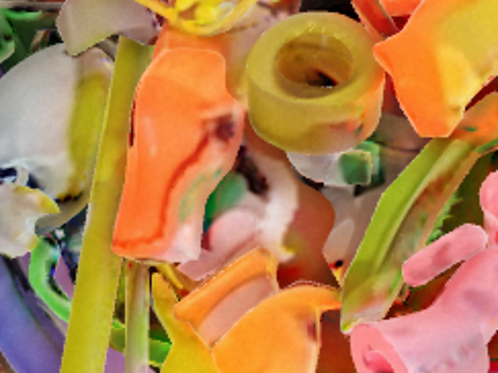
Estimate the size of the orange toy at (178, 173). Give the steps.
Real size ≈ 7.8 cm
Edge pixels: (166, 264), (196, 49)
Apparent size = √((196 - 166)² + (264 - 49)²) = 217 px
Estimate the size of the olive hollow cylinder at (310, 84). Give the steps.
Real size ≈ 4.7 cm
Edge pixels: (247, 84), (382, 84)
Apparent size = 382 - 247 = 135 px
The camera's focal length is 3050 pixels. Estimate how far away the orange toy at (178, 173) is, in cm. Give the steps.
Distance from the camera = focal length · real size / apparent size = 3050 · 7.8 / 217 = 109.6 cm
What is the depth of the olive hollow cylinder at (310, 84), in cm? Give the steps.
Distance from the camera = focal length · real size / apparent size = 3050 · 4.7 / 135 = 106.2 cm
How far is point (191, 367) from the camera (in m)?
1.09
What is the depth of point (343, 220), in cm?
108.8
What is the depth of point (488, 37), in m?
1.04
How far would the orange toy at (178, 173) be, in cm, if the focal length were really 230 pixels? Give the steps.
Distance from the camera = focal length · real size / apparent size = 230 · 7.8 / 217 = 8.3 cm
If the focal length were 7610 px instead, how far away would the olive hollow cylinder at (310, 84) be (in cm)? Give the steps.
Distance from the camera = focal length · real size / apparent size = 7610 · 4.7 / 135 = 264.9 cm
